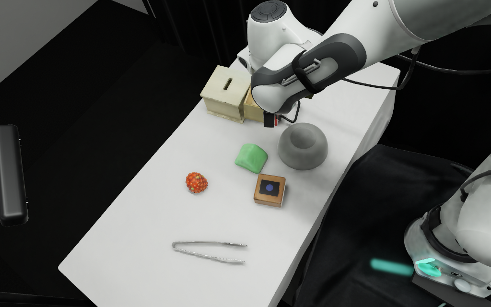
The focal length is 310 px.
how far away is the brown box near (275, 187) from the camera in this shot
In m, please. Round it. Along the camera's viewing axis, the brown box near (275, 187) is 0.94 metres out.
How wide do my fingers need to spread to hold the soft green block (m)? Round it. Measured across, the soft green block comes to 0.09 metres.
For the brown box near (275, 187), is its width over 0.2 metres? no
